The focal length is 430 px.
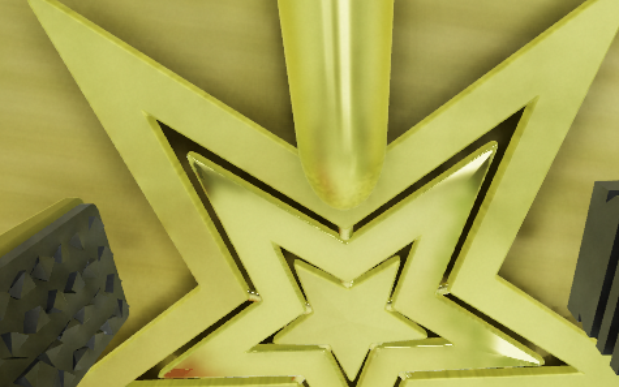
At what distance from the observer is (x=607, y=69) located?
0.251 feet

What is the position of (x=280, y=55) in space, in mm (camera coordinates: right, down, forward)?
(-5, -25, 82)

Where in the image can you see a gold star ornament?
(325, 30)

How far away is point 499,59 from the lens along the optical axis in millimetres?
78

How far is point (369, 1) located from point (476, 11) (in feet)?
0.09

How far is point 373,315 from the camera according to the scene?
0.09 meters

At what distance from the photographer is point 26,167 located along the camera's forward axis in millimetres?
94

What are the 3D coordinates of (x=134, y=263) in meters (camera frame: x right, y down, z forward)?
(-0.039, 0.016, 0.099)

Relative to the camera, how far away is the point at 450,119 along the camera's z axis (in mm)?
73

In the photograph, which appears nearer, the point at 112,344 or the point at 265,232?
the point at 265,232

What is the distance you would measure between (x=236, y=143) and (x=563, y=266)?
0.07 meters

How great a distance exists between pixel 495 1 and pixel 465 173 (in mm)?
31

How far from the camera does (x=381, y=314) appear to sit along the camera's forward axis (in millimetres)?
90

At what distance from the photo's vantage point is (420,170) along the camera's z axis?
3.03 inches

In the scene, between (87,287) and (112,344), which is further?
(112,344)

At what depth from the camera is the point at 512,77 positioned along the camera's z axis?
0.07 m

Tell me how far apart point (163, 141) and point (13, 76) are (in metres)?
0.03
